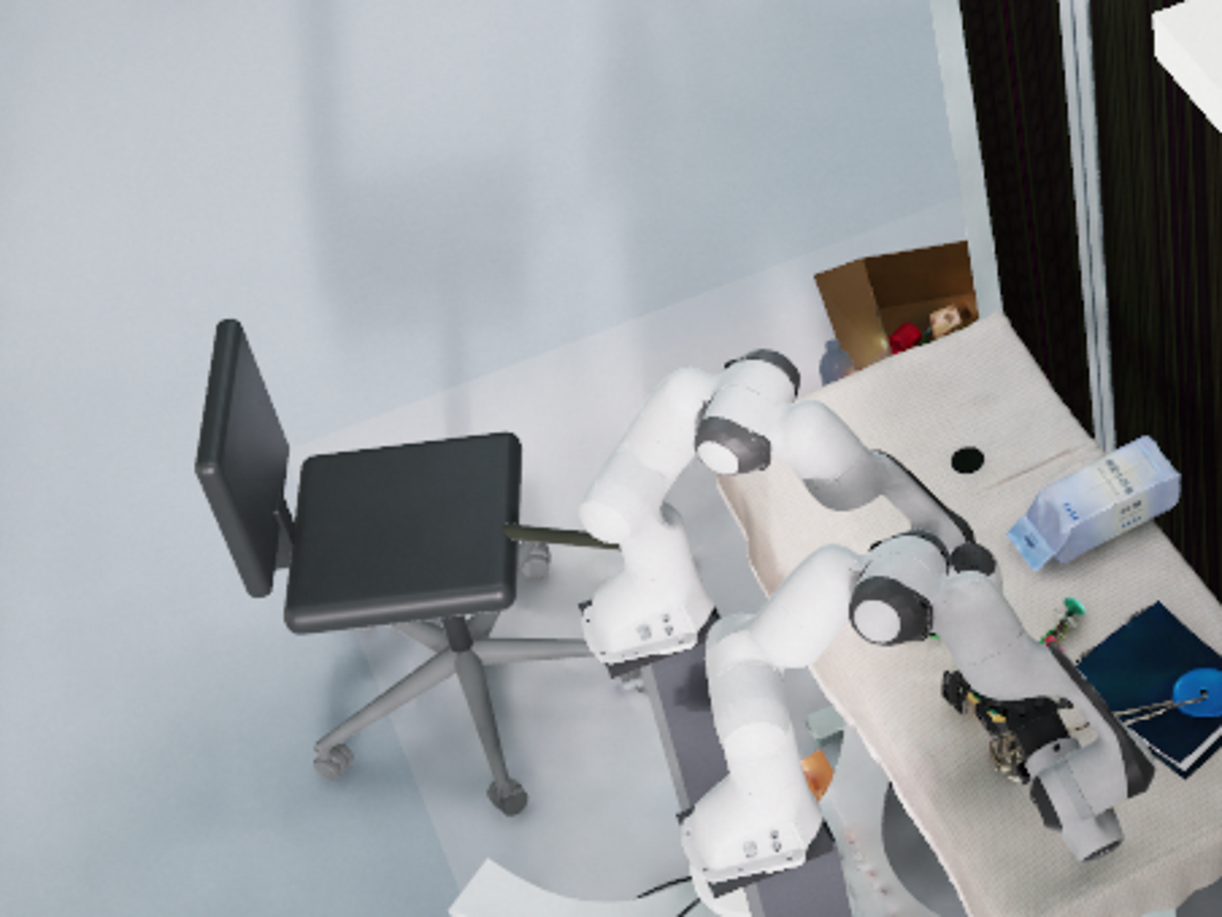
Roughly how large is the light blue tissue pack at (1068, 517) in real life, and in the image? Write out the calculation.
Physical size ≈ 29.7 cm
Opposite edges: (1014, 546), (1170, 464)
Size in the image = √((1170 - 1014)² + (546 - 464)²) = 176 px
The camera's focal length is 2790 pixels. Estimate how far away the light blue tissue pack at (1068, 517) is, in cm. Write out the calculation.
Distance = focal length × physical size / size in the image = 2790 × 29.7 / 176 = 470.8 cm
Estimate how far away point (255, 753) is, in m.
5.634
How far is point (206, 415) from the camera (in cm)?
499.5
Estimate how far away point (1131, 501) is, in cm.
468.5
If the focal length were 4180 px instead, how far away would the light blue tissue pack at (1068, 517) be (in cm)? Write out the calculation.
Distance = focal length × physical size / size in the image = 4180 × 29.7 / 176 = 705.4 cm
